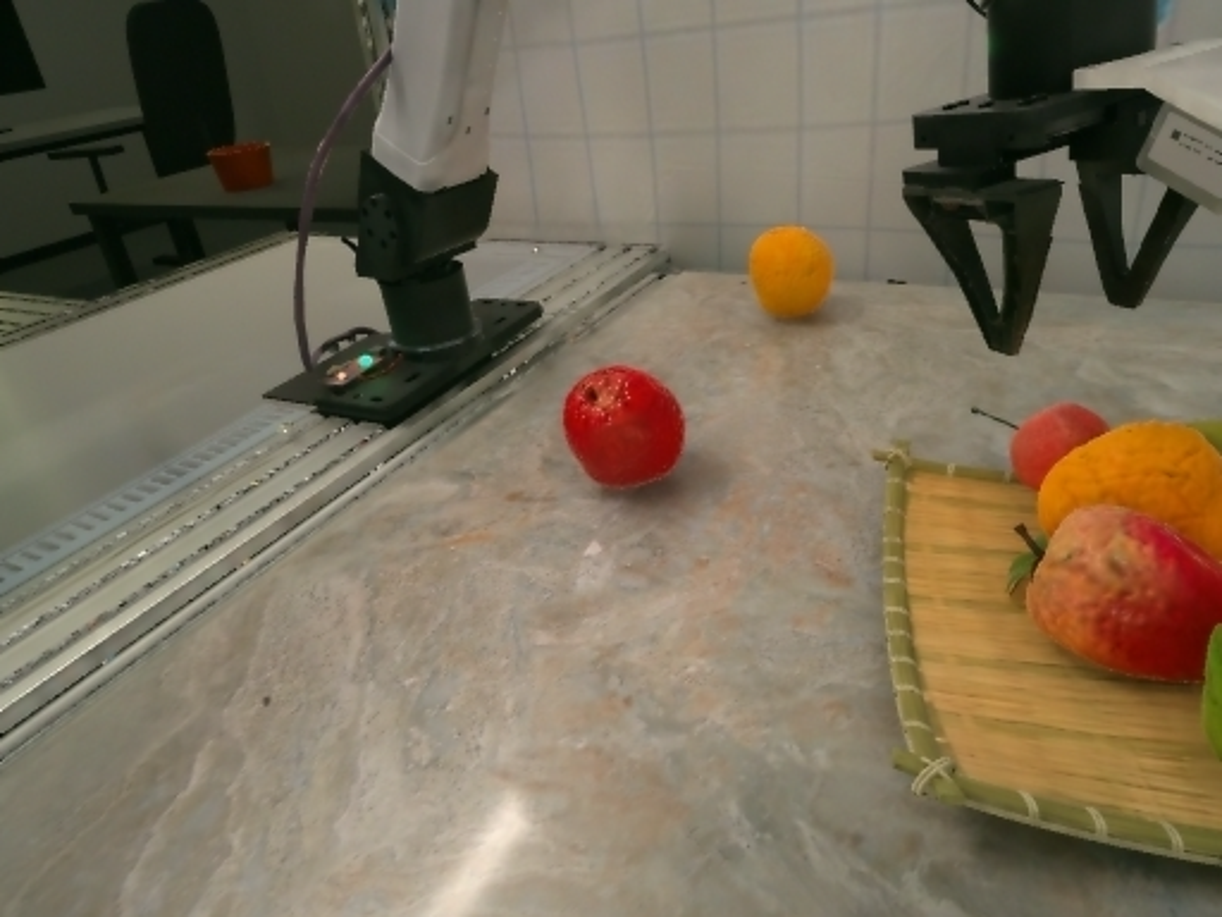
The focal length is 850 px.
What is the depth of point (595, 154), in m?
0.862
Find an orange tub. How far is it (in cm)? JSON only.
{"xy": [232, 175], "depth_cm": 138.9}
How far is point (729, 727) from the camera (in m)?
0.316
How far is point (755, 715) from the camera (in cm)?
32.0
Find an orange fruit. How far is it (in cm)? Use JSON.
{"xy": [807, 261], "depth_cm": 63.2}
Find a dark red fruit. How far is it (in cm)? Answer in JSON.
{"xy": [628, 435], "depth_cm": 43.0}
